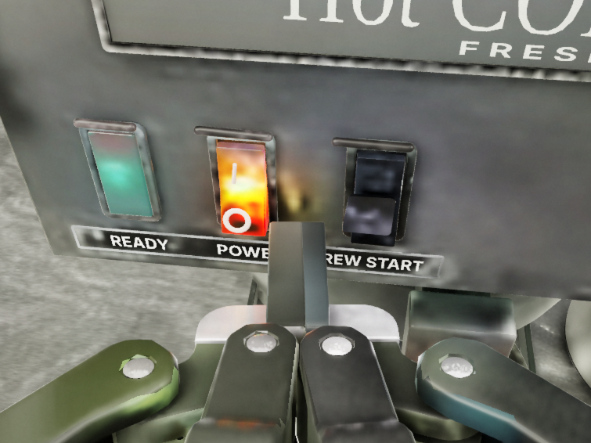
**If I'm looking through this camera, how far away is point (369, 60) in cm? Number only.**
12.9

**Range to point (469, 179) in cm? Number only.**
15.2

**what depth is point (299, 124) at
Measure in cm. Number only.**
14.7

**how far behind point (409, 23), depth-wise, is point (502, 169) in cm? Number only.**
2.6

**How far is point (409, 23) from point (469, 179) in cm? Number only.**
4.2

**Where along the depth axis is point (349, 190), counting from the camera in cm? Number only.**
15.6

